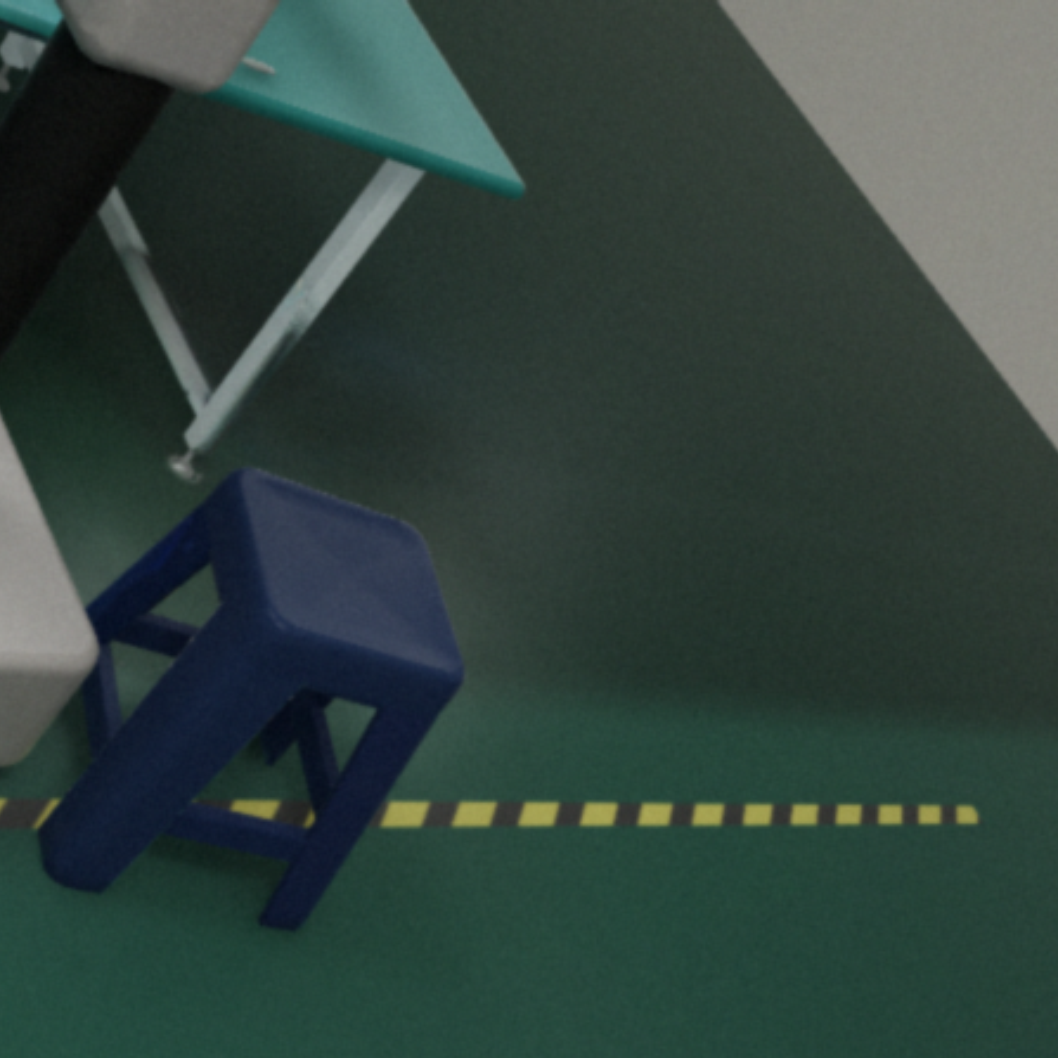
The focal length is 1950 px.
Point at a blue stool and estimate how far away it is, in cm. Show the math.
Position in the image: (271, 663)
Opposite edges: (230, 849), (308, 488)
Span in the image = sqrt((308 - 230)^2 + (849 - 488)^2) = 369 px
Real span: about 46.6 cm
Distance from the camera = focal length * real span / span in the image = 1950 * 46.6 / 369 = 246.3 cm
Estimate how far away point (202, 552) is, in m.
2.384
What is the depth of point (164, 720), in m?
2.328
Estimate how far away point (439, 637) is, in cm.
242.7
